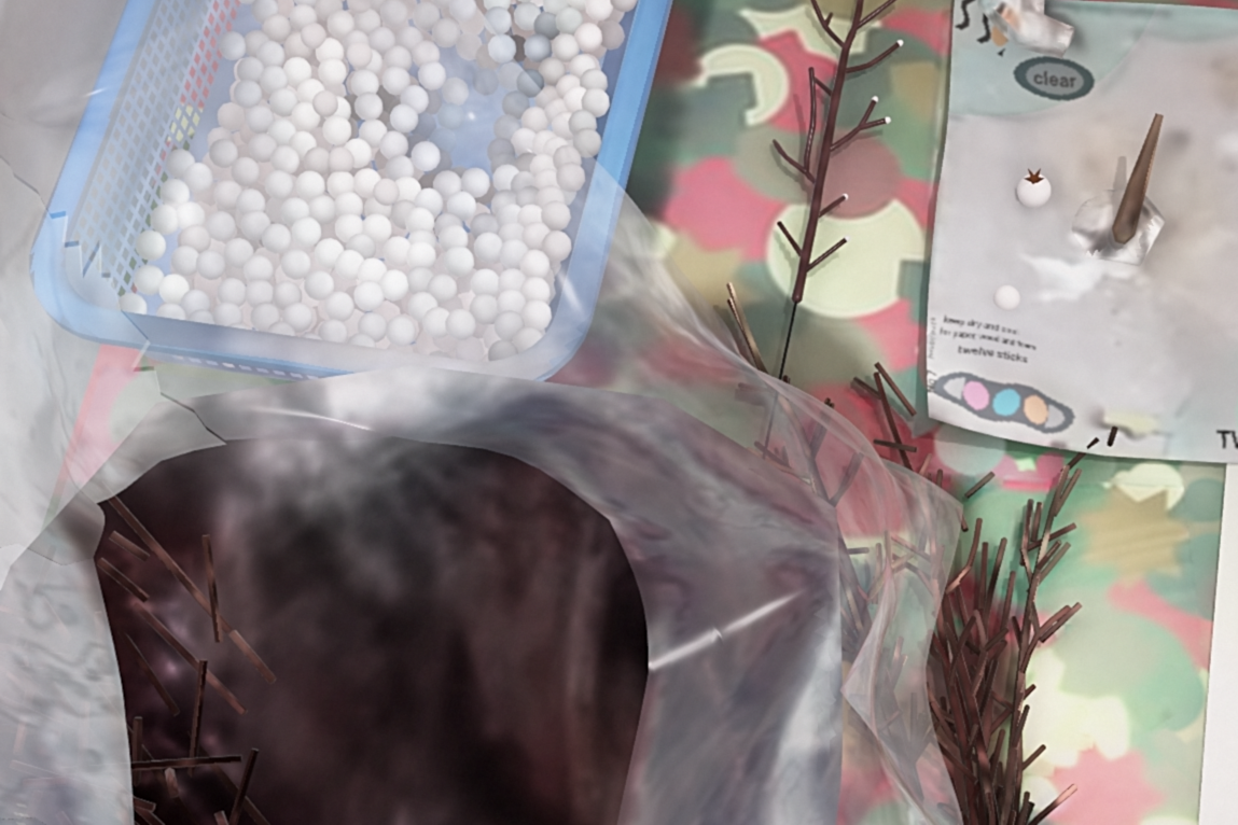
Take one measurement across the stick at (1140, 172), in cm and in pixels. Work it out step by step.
True size ~ 4.8 cm
Opposite edges: (1120, 243), (1157, 113)
Size in pixels = sqrt((1157 - 1120)**2 + (243 - 113)**2) = 135 px
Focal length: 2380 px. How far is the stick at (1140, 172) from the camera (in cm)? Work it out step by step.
Distance = focal length * true size / size in pixels = 2380 * 4.8 / 135 = 84.6 cm
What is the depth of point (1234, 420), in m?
0.839
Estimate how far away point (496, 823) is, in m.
0.659
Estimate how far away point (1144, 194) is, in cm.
85.7
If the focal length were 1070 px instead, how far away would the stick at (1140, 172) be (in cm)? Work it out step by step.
Distance = focal length * true size / size in pixels = 1070 * 4.8 / 135 = 38.0 cm
